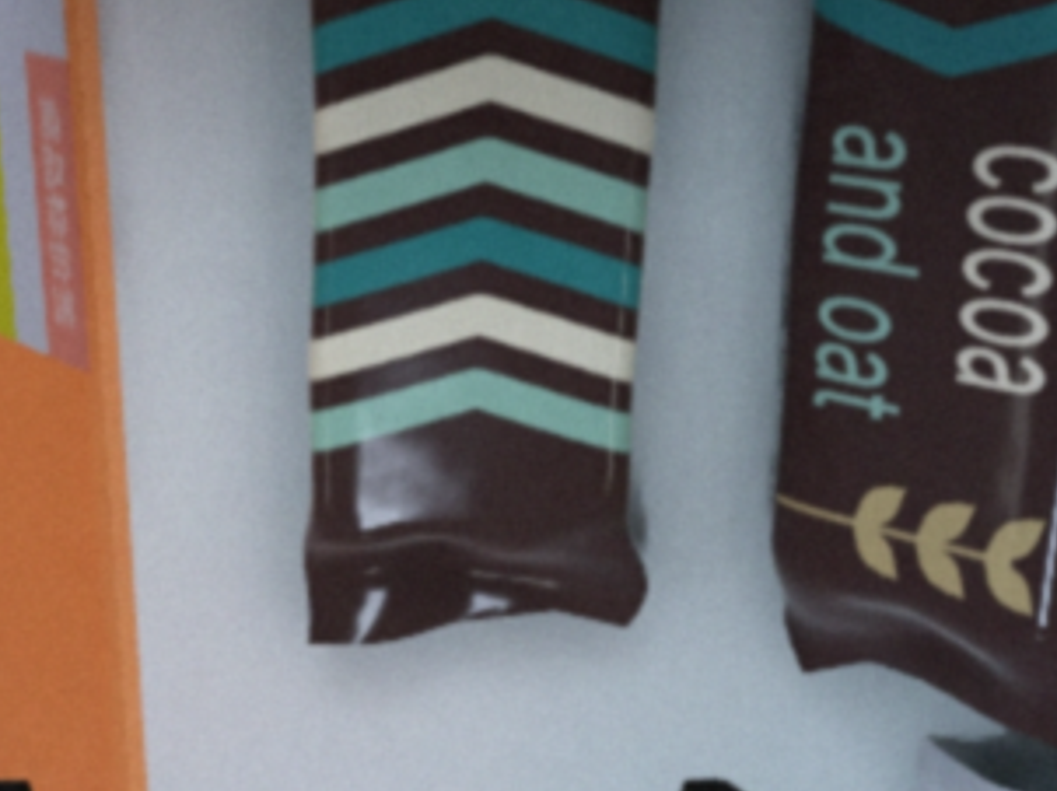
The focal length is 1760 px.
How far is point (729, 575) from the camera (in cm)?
20.6
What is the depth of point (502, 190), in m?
0.173
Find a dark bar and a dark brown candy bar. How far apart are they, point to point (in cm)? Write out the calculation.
Dark bar: pixel (1034, 120), depth ≈ 16.1 cm
Dark brown candy bar: pixel (439, 40), depth ≈ 16.8 cm
Offset across the image ≈ 5.5 cm
Depth offset = 16.8 − 16.1 = 0.7 cm
Total distance = √(offset across the image² + depth offset²) = √(5.5² + 0.7²) = 5.5 cm
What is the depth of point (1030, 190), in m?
0.163
